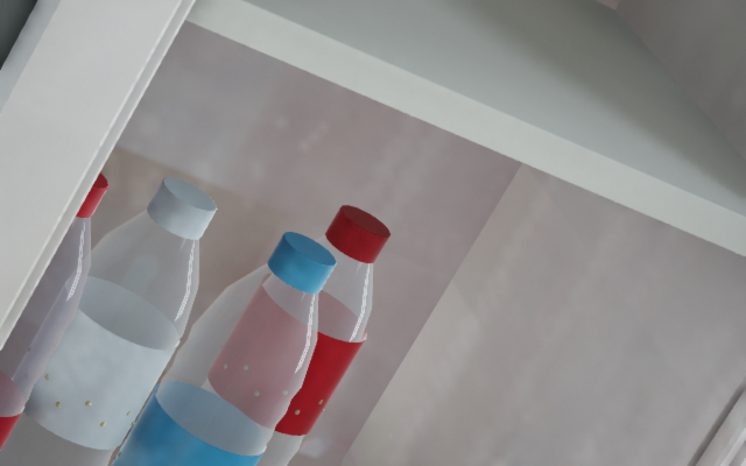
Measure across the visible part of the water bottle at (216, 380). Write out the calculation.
True size ≈ 6.0 cm
Edge pixels: (175, 356), (280, 418)
Apparent size = √((280 − 175)² + (418 − 356)²) = 122 px
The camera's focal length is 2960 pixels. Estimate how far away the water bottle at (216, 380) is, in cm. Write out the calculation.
Depth = focal length × true size / apparent size = 2960 × 6.0 / 122 = 145.6 cm
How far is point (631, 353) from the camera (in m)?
1.501
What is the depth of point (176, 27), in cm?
122.4
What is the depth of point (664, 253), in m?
1.505
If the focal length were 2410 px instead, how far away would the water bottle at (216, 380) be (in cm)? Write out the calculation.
Depth = focal length × true size / apparent size = 2410 × 6.0 / 122 = 118.5 cm
